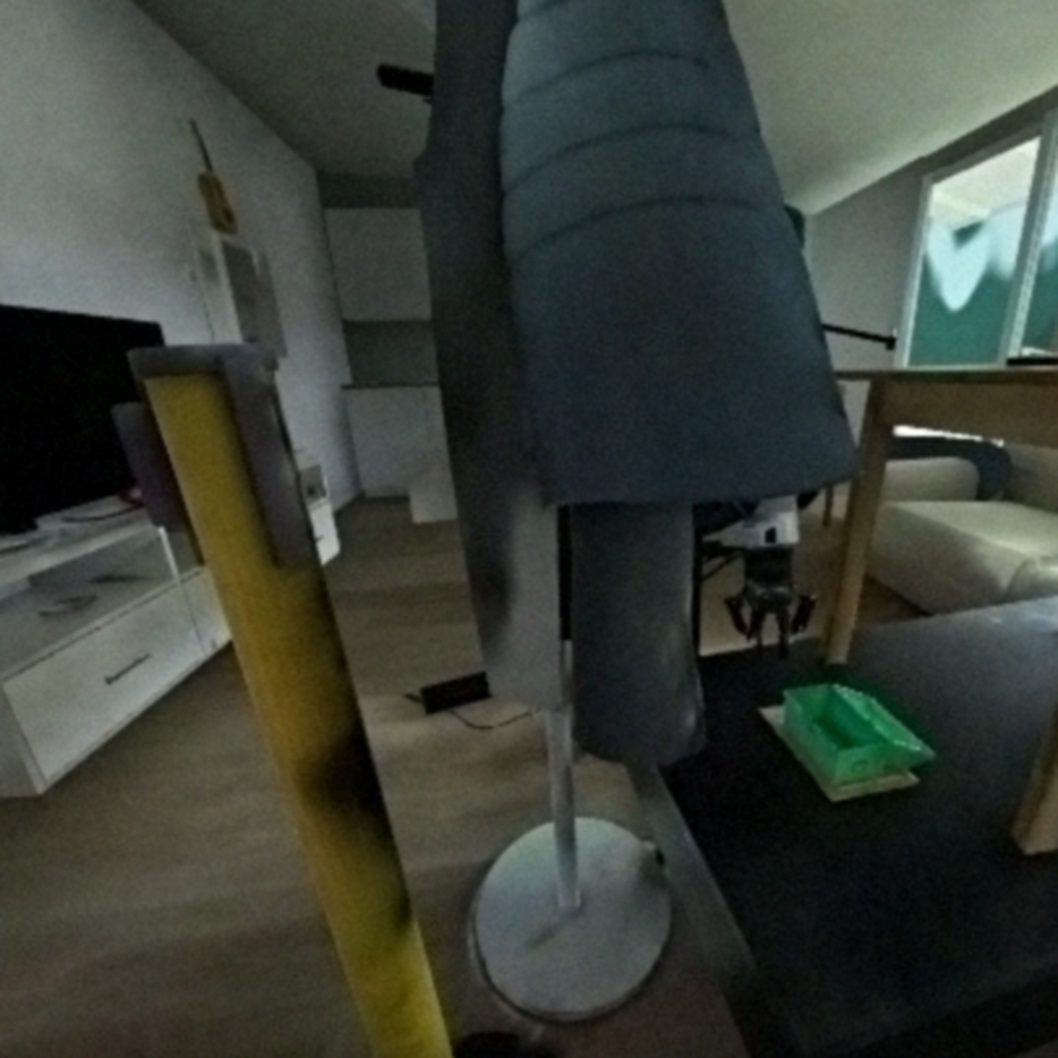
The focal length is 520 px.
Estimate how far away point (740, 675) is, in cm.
96.8
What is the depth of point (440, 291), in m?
0.504
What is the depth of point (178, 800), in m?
1.263
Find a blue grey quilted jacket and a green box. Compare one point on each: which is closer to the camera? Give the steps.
Blue grey quilted jacket: at (607, 262), depth ≈ 44.2 cm
Green box: at (818, 722), depth ≈ 81.6 cm
Depths: 44.2 < 81.6
Closer: blue grey quilted jacket
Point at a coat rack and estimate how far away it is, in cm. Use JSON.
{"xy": [565, 960], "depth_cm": 86.8}
